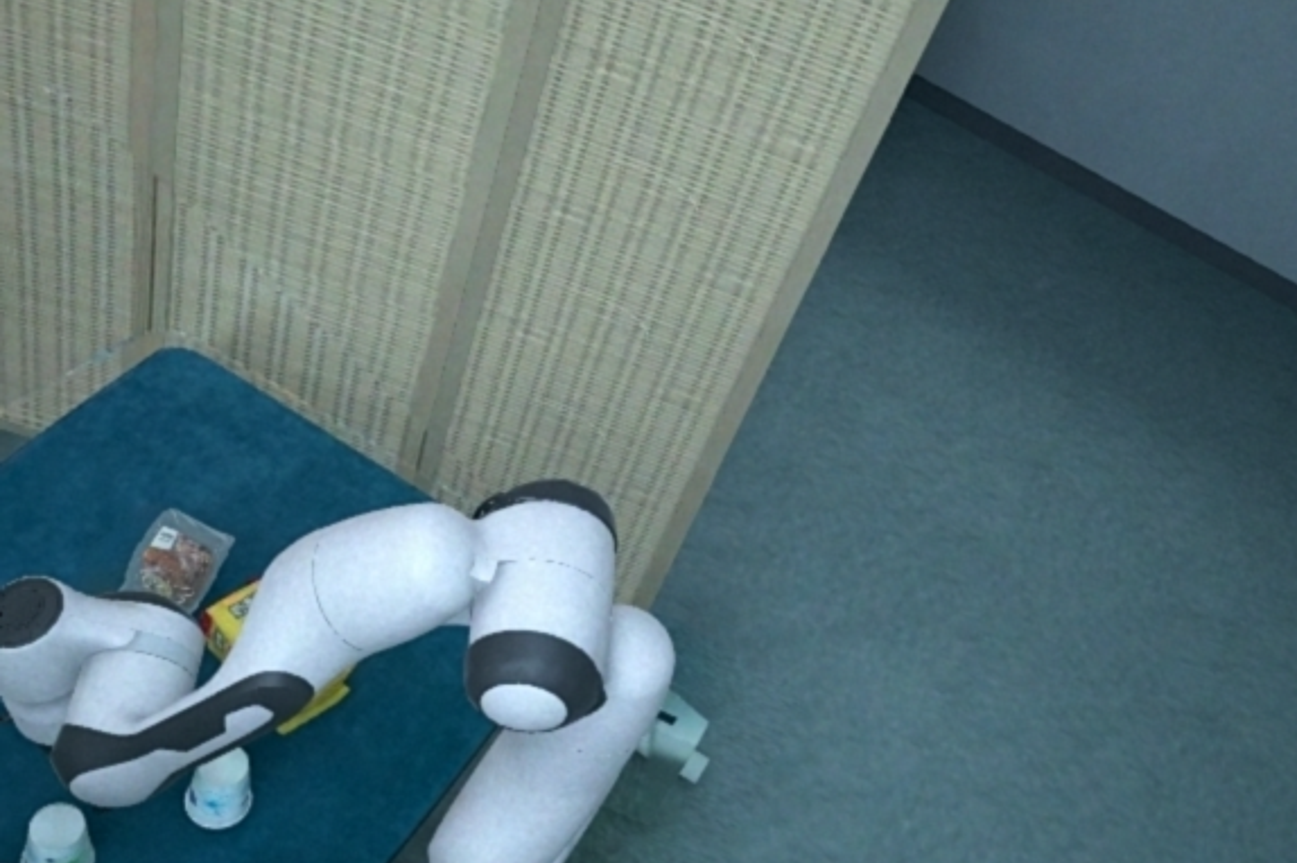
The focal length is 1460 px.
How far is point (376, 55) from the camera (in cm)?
209.0
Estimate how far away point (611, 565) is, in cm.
120.3
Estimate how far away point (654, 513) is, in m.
2.633
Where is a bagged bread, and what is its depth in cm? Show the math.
Pixel: (184, 568)
Opposite edges: (138, 545), (212, 581)
Apparent size = √((212 - 138)² + (581 - 545)²) = 82 px
Real size ≈ 9.9 cm
Depth = focal length · real size / apparent size = 1460 · 9.9 / 82 = 176.3 cm
